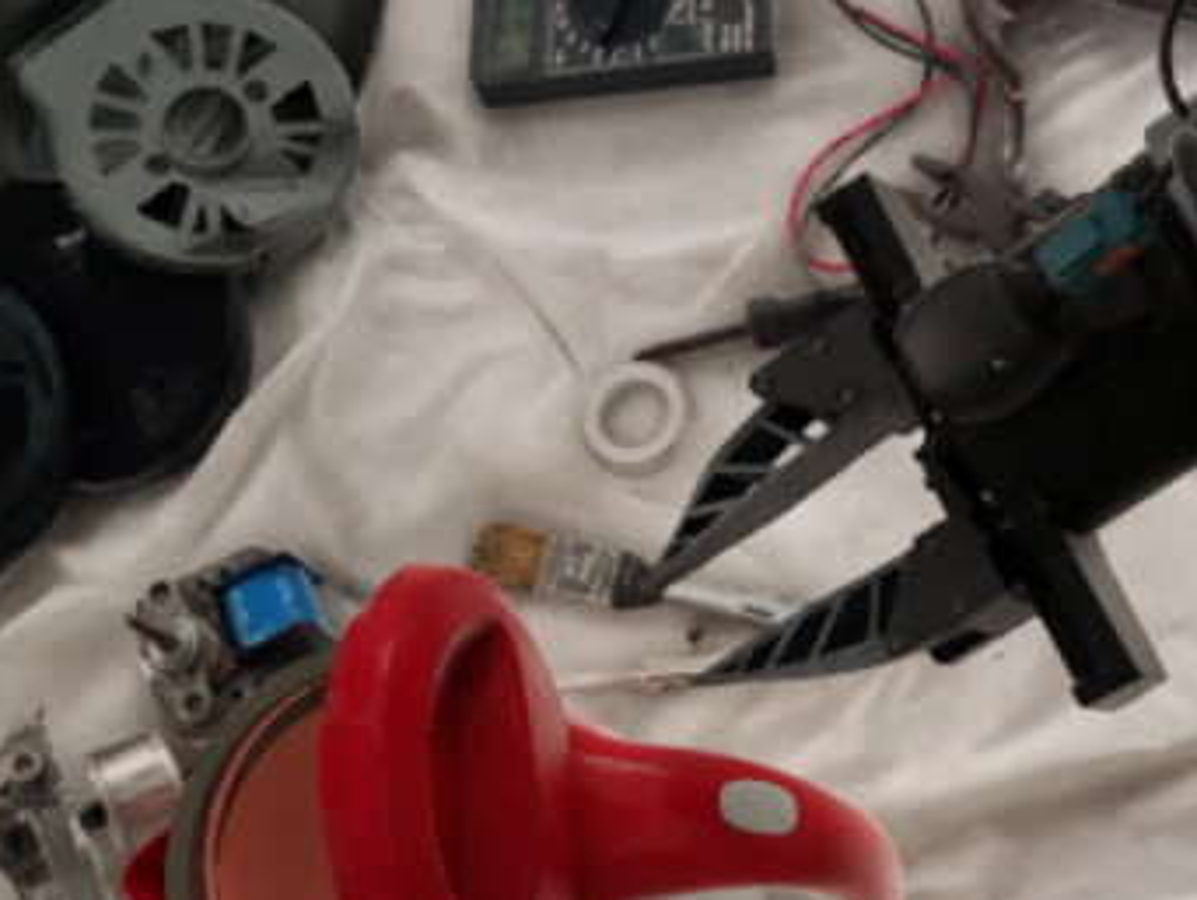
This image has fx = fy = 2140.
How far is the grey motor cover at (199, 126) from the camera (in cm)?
91.8
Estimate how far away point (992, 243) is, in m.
0.820
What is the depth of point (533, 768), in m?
0.532
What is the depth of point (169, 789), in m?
0.838
